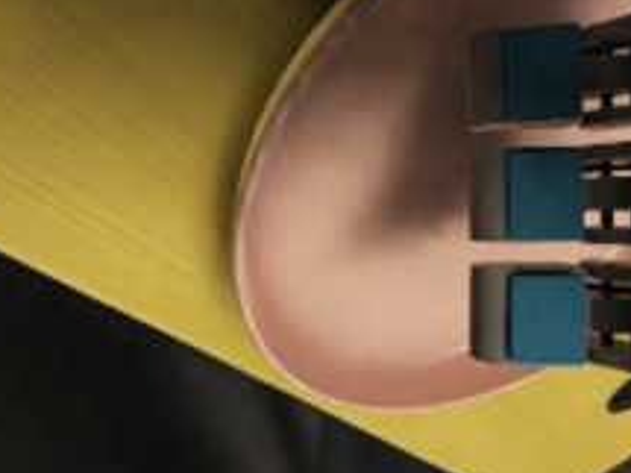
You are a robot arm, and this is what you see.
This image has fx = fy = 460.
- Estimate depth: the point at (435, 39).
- Roughly 0.14 m.
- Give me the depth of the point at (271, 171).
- 0.15 m from the camera.
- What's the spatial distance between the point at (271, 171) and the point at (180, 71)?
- Just about 0.04 m.
